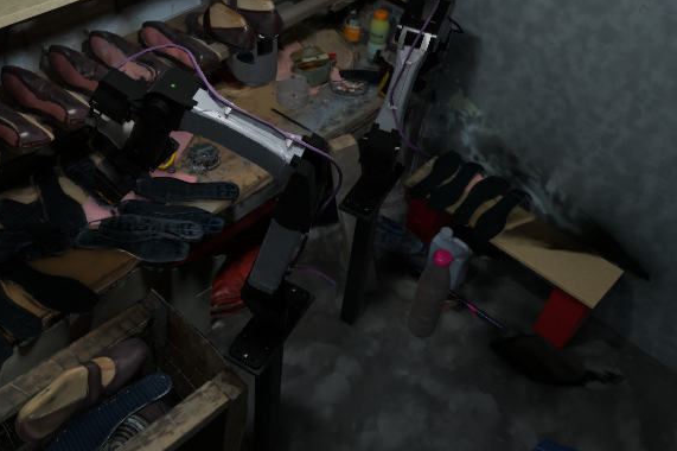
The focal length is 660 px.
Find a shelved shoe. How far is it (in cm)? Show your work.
Location: (49, 101)
Opposite edges: (35, 114), (51, 82)
Apparent span = √((51 - 35)² + (114 - 82)²) = 36 px
Physical span ≈ 7.5 cm
Depth = focal length × physical span / apparent span = 660 × 7.5 / 36 = 137.5 cm
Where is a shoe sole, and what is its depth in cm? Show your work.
Location: (168, 188)
Opposite edges: (133, 189), (239, 189)
Apparent span = 239 - 133 = 106 px
Physical span ≈ 24.3 cm
Depth = focal length × physical span / apparent span = 660 × 24.3 / 106 = 151.3 cm
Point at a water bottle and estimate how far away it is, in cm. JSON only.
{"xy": [409, 245], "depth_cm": 210.2}
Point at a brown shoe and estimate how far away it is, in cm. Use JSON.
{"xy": [127, 362], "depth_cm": 124.7}
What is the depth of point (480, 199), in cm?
194.4
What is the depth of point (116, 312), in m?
1.46
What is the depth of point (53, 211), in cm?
148.8
